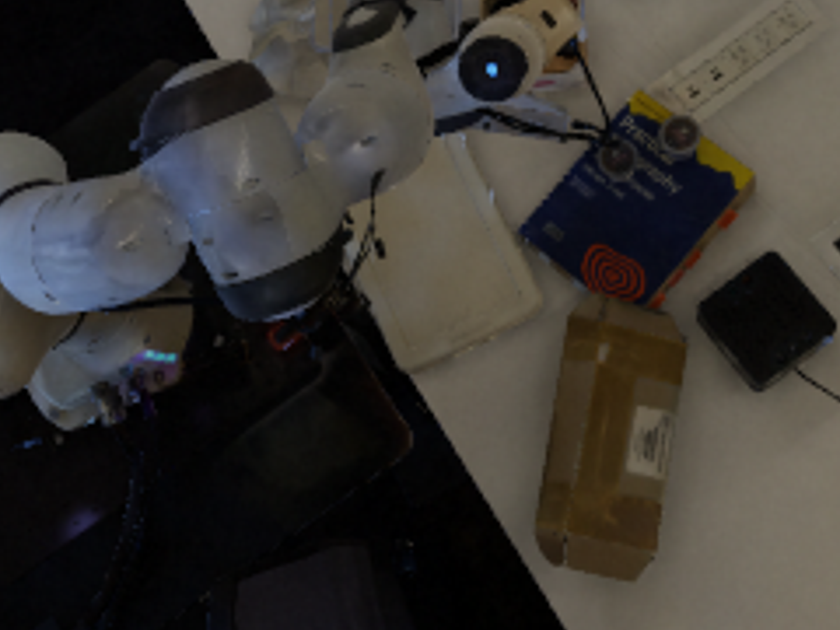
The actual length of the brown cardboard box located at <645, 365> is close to 0.3 metres.
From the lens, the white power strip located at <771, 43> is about 1.7 metres away.
